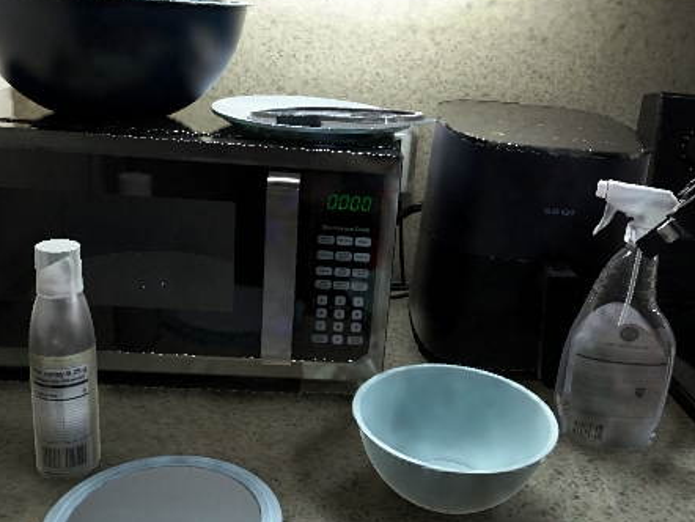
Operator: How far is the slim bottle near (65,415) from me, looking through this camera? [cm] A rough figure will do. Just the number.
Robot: 66
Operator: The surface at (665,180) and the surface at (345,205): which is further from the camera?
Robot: surface at (665,180)
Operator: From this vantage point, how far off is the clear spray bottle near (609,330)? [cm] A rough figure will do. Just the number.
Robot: 74
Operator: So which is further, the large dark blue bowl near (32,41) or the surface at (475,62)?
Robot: surface at (475,62)
